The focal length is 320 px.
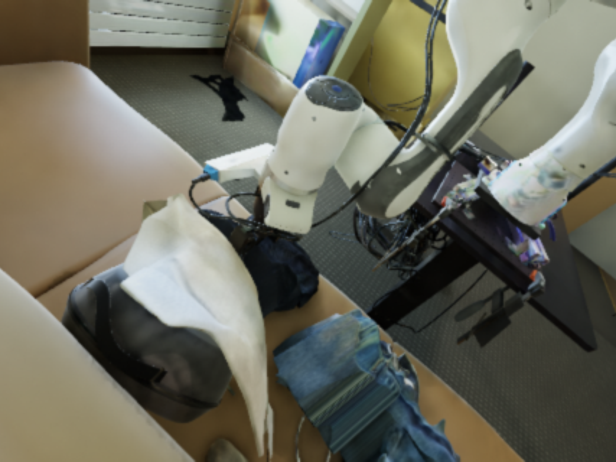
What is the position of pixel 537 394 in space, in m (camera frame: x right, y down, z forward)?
(1.168, 0.829, 1.564)

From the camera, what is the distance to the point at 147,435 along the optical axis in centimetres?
26.0

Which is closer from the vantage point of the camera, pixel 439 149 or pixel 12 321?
pixel 12 321

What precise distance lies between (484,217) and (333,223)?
0.98m

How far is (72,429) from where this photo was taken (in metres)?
0.19

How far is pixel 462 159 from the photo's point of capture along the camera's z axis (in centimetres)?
96.0

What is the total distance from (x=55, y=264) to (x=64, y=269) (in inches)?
0.65

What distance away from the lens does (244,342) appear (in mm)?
391

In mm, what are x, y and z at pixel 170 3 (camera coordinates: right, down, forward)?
(-695, -1165, 1666)

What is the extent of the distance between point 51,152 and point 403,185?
2.546ft

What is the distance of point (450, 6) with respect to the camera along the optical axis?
0.38 m

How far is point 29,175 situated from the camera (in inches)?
27.17

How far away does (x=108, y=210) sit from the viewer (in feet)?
2.27

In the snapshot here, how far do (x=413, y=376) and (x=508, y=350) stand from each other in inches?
53.05

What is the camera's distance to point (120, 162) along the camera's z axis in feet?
2.51

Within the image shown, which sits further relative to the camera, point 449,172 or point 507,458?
point 449,172

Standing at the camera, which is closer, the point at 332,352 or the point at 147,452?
the point at 147,452
